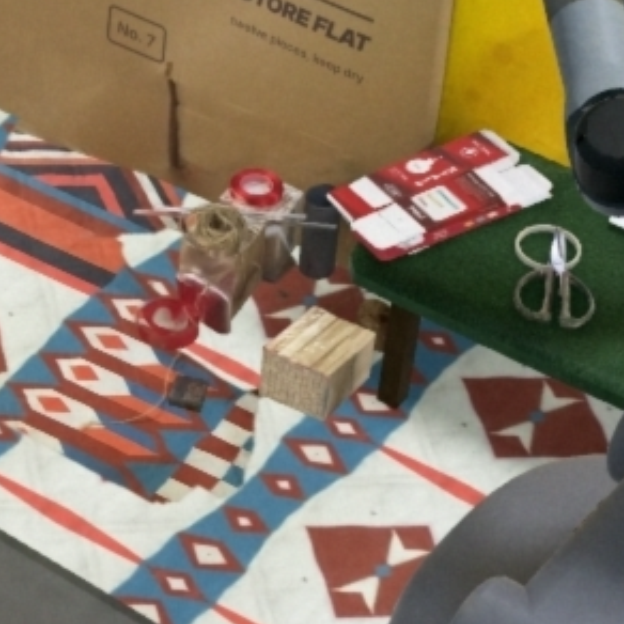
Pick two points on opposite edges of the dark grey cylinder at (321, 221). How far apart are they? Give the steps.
Actual size ≈ 14.6 cm
Opposite edges: (315, 279), (325, 184)
Size in the image = √((325 − 315)² + (279 − 184)²) = 96 px
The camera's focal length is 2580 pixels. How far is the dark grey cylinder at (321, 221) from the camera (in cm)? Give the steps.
Depth = focal length × actual size / size in the image = 2580 × 14.6 / 96 = 392.4 cm
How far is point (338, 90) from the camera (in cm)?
368.9
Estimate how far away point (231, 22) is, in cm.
375.2
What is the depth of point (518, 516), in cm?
309.8
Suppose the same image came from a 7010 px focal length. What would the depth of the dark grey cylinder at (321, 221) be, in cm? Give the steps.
Depth = focal length × actual size / size in the image = 7010 × 14.6 / 96 = 1066.1 cm
